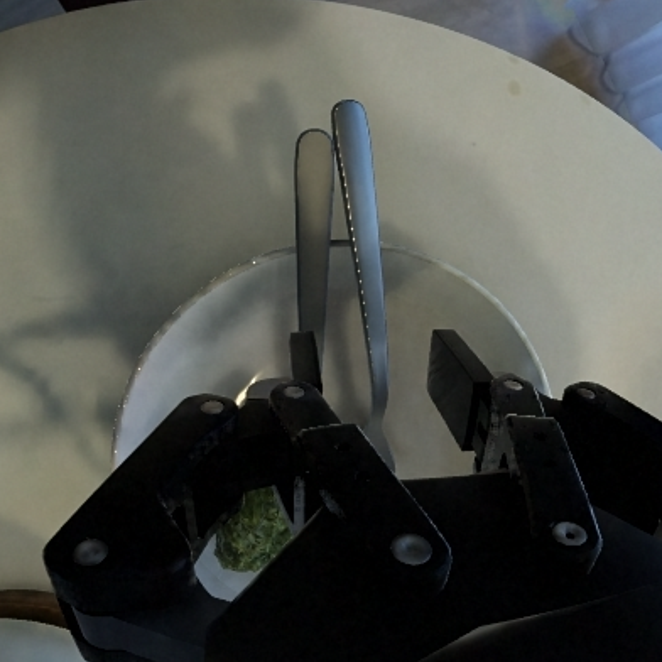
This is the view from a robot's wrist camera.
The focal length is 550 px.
Which way is the silver utensil located at (311, 259) from the hand, and how far along each of the hand's axes?
Options: 0.016 m left, 0.023 m down, 0.032 m forward | 0.016 m left, 0.023 m up, 0.032 m forward
0.016 m left, 0.023 m up, 0.032 m forward
If the gripper moves 0.2 m in the direction it points, is it still short of the spot at (477, 146), or not?
Options: Yes | No
No
Which way must you shift to be aligned with the spot at (477, 146): left or right?
Options: right | left
right
